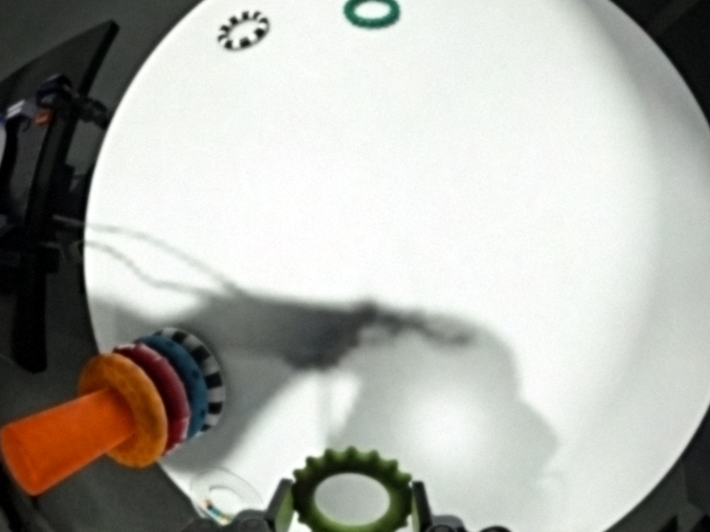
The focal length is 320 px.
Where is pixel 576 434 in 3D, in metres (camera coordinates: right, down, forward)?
(0.227, 0.170, 0.245)

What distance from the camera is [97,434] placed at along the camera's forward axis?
13.4cm

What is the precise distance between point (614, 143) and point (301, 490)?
0.42 meters

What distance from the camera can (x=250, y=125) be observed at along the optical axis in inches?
11.12

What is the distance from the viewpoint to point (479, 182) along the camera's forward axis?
0.877 feet

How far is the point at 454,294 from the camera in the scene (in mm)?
262

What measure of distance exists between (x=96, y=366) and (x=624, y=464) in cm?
53.3

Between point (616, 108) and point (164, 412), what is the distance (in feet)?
1.77

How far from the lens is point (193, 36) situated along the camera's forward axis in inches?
11.72

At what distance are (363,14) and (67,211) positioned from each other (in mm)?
725

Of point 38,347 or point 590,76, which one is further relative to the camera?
point 38,347

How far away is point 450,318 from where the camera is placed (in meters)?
0.26

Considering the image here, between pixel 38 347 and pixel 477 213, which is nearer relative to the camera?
pixel 477 213

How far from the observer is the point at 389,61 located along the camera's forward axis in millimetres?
280

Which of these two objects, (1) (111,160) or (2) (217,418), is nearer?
(2) (217,418)

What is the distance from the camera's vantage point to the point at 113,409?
0.16 meters

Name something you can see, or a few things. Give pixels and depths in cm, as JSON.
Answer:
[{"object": "orange stacking post", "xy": [50, 442], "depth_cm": 9.8}, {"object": "yellow green ring", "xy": [378, 464], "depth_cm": 12.7}]

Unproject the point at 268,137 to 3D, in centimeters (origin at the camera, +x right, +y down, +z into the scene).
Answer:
(-8.1, -12.1, 28.0)
